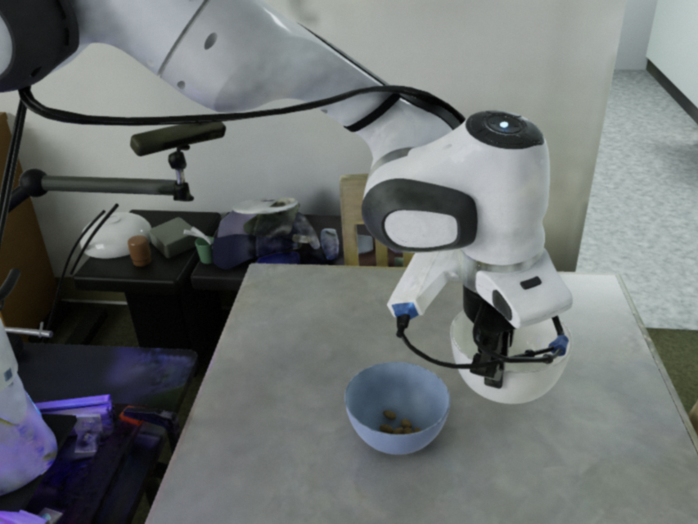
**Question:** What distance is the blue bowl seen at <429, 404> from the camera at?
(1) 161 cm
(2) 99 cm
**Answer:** (2)

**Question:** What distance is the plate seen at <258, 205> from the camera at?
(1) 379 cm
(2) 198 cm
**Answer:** (2)

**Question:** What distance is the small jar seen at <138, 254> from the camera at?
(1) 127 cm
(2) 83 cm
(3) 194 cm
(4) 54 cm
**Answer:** (3)

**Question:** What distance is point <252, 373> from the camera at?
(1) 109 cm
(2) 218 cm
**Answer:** (1)

